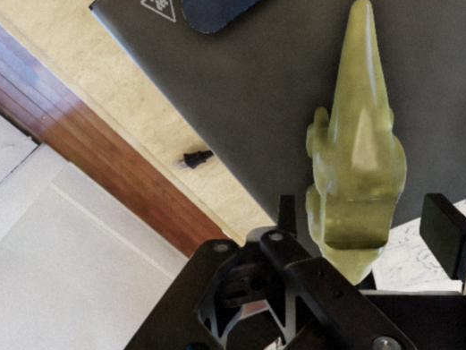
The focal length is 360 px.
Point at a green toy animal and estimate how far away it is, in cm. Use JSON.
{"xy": [368, 183], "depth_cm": 15.3}
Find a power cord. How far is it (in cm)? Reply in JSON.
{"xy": [197, 160], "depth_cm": 43.7}
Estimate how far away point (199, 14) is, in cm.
15.0
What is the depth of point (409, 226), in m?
0.416
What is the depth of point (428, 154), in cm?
20.6
